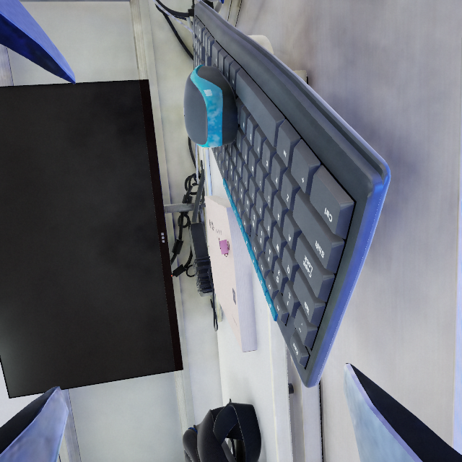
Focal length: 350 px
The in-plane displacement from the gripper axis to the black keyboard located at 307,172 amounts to 4.4 cm right and 5.1 cm up.
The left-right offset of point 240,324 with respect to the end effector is 2.6 cm right.
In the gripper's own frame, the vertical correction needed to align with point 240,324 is 14.8 cm down.
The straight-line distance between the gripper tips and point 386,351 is 19.1 cm.
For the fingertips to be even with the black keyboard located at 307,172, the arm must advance 7.2 cm.
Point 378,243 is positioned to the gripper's right.
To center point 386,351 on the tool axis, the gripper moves 12.2 cm right and 8.6 cm down.
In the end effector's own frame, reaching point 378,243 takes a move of 11.5 cm right, 1.3 cm down and 14.2 cm forward.
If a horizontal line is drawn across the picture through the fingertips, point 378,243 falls above it.
